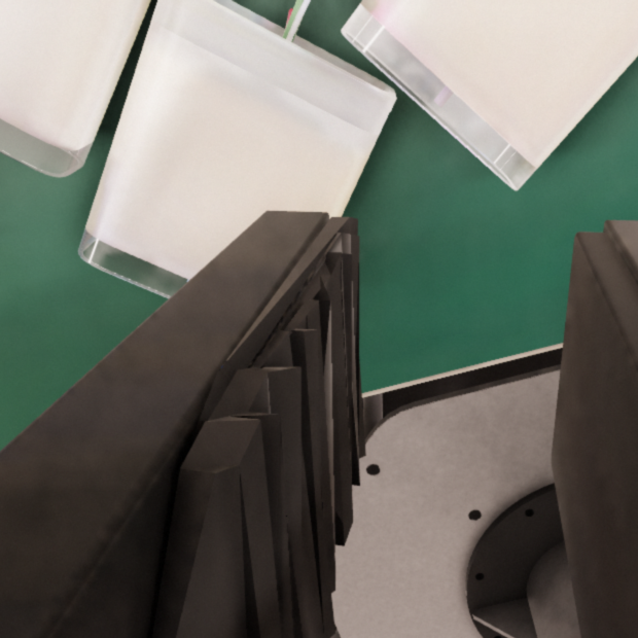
Camera distance of the spot at pixel (x=415, y=51)?
Options: 5.0 in | 1.1 in | 0.5 in | 2.3 in
5.0 in
teleop check: sideways distance from claw to the spot at pixel (x=415, y=51), in inches?
0.3 in left.
Per the end effector's camera, does it need to go up or down to point at the spot at pixel (x=415, y=51)?
Options: up | down
up
